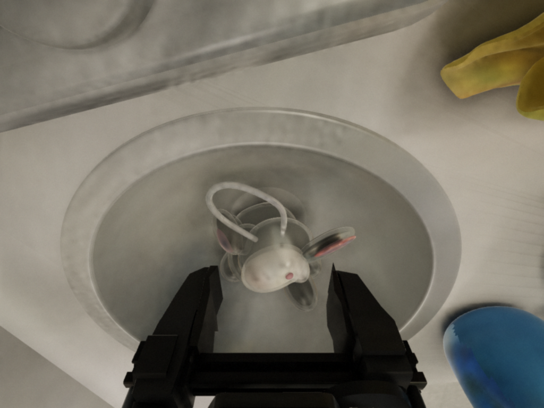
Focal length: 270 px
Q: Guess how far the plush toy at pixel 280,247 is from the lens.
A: 11.7 centimetres.
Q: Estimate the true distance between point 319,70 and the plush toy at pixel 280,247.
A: 7.3 centimetres.
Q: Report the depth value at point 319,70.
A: 6.8 centimetres.
